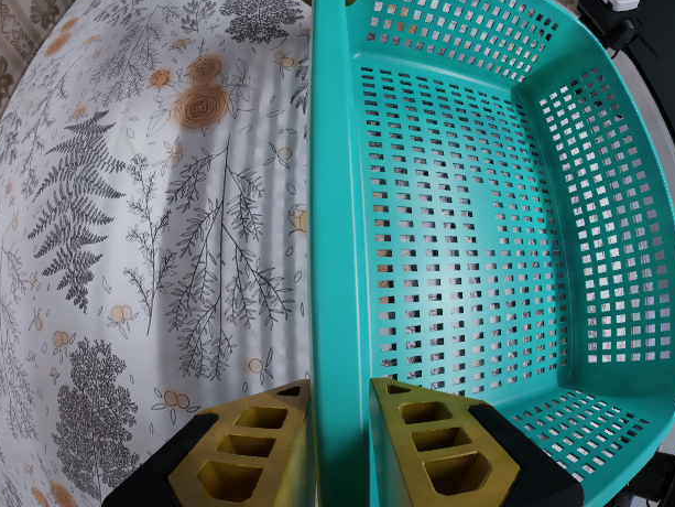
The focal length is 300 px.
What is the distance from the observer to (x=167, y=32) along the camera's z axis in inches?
7.61

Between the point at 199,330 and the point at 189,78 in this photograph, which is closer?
the point at 199,330

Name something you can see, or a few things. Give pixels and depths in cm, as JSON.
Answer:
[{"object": "teal plastic basket", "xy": [334, 207], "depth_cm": 6.8}]

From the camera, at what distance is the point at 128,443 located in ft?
0.428

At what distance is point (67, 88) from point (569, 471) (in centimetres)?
46.5

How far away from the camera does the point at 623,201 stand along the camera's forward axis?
0.508 feet

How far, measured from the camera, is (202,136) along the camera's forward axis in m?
0.179

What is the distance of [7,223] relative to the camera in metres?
0.137

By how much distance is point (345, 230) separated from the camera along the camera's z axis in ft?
0.221

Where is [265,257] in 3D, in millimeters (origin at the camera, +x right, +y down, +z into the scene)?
(-42, 2, 170)

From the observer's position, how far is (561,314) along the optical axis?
19.5 centimetres

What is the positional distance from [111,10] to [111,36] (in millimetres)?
70

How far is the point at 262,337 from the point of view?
16.1 centimetres

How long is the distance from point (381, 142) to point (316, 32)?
0.119 metres

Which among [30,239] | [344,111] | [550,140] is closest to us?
[344,111]

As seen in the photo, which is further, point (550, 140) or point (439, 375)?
point (550, 140)

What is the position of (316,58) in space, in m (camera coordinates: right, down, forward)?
(-0.006, -0.059, 0.078)

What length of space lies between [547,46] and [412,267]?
9.81 inches
